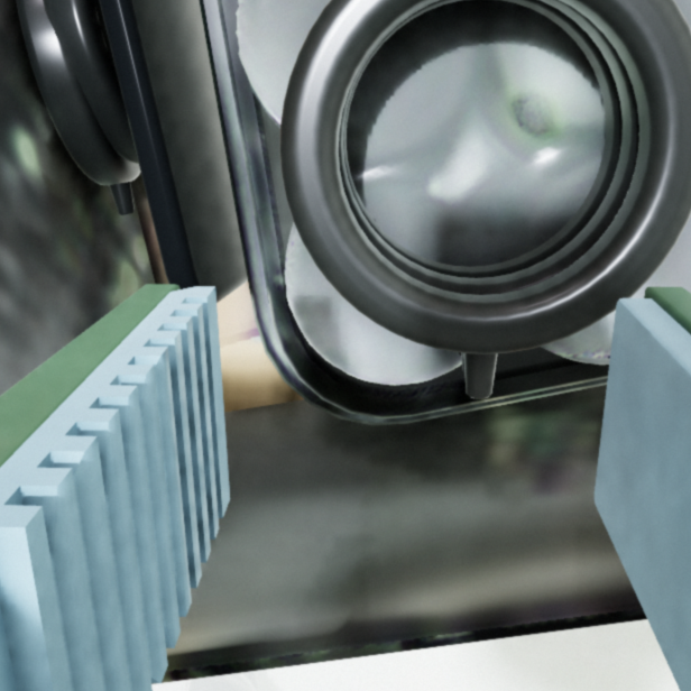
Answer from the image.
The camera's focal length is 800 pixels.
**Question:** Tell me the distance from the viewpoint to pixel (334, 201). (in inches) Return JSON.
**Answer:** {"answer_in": 4.5}

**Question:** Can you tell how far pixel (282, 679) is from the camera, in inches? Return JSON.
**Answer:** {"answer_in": 10.7}

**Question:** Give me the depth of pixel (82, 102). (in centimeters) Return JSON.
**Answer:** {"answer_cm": 17.0}

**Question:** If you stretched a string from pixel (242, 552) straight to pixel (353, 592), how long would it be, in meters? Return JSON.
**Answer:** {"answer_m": 0.030}

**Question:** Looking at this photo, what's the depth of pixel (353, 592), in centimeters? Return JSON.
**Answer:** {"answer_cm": 14.0}

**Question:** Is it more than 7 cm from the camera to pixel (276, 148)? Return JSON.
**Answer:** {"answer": true}

